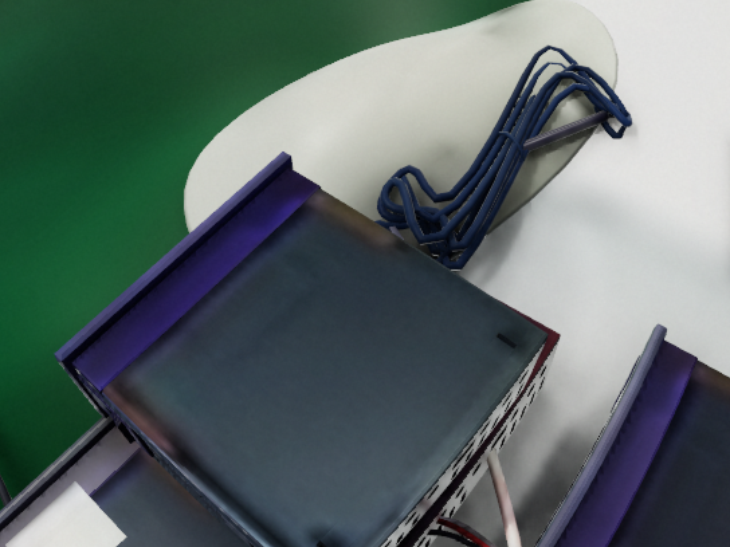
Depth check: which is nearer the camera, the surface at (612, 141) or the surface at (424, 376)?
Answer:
the surface at (424, 376)
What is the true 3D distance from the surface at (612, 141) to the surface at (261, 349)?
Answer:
180 millimeters
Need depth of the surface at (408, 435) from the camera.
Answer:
136 millimeters
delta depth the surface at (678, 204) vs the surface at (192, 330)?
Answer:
91 millimeters
